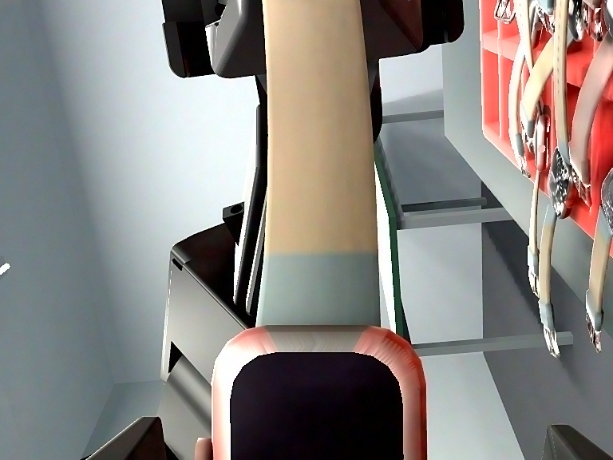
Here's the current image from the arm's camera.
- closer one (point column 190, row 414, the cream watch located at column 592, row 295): The cream watch located at column 592, row 295
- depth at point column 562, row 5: 15.9 in
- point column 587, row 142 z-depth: 15.4 in
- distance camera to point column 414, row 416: 4.5 in
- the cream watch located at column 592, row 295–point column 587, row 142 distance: 3.8 in
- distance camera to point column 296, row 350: 4.6 in
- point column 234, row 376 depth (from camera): 4.6 in
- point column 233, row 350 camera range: 4.6 in
